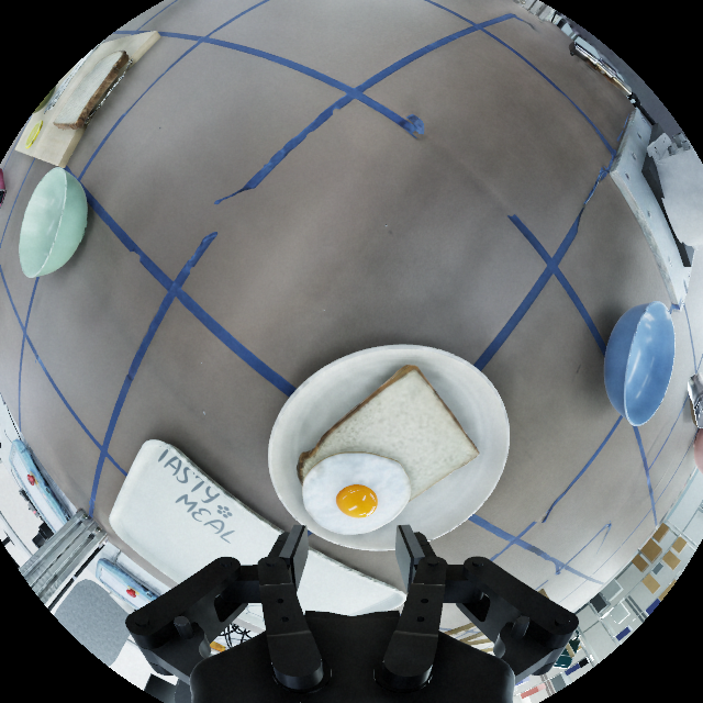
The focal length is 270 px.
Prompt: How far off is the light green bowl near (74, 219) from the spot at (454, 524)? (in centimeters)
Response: roughly 47 centimeters

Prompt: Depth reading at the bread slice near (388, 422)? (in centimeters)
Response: roughly 20 centimeters

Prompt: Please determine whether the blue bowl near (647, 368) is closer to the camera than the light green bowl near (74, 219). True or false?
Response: false

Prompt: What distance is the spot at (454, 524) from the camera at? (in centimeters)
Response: roughly 21 centimeters

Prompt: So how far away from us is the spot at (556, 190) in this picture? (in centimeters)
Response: roughly 19 centimeters

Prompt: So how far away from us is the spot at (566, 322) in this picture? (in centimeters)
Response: roughly 21 centimeters

